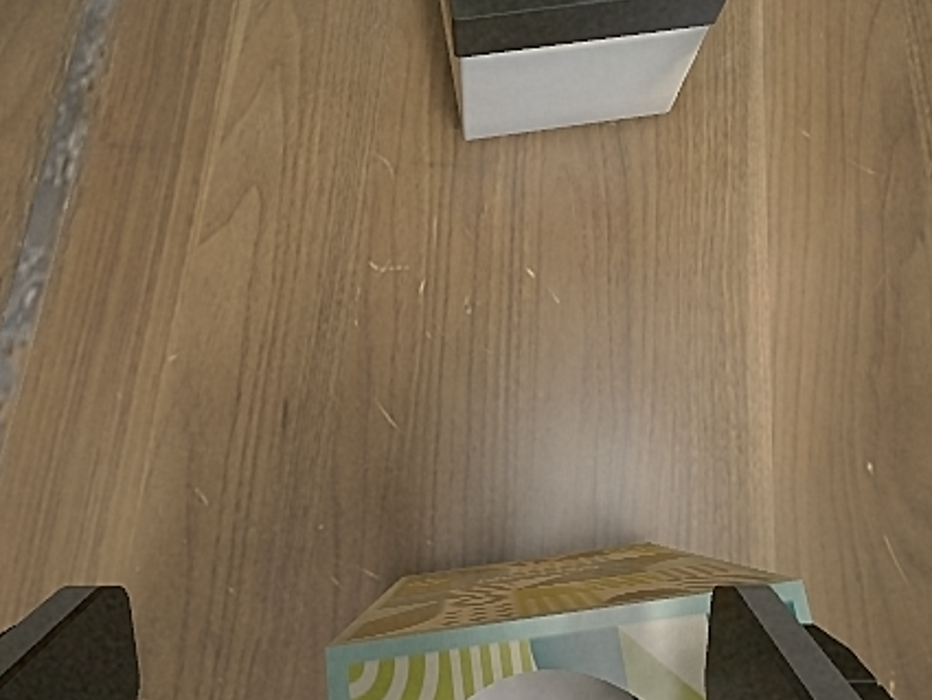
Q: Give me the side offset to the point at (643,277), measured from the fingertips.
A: 86 mm right
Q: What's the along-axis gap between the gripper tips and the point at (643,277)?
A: 210 mm
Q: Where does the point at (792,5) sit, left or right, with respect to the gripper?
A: right
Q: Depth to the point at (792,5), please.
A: 331 mm
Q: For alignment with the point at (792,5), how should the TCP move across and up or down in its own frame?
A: 179 mm right and 181 mm up
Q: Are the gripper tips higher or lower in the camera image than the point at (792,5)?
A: lower
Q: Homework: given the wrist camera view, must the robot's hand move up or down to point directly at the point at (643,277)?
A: up
